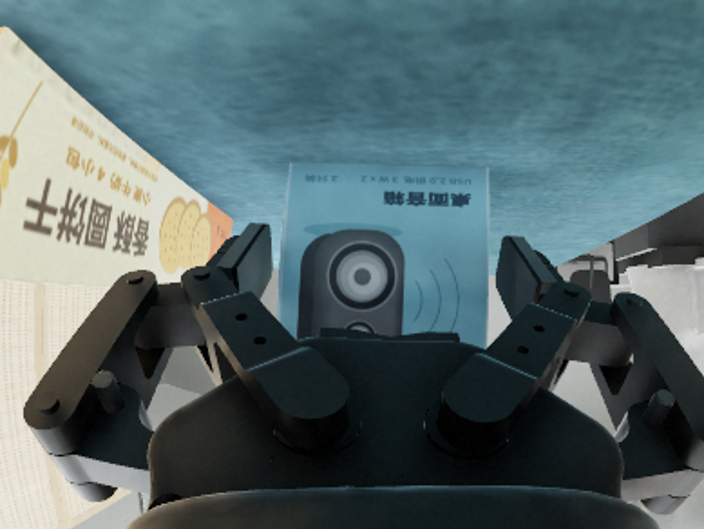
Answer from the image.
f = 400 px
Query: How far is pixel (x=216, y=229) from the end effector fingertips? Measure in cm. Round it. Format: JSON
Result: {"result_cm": 13}
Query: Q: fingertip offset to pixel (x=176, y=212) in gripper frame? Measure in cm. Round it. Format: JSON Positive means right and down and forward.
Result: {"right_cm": -9, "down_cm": -1, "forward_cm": 1}
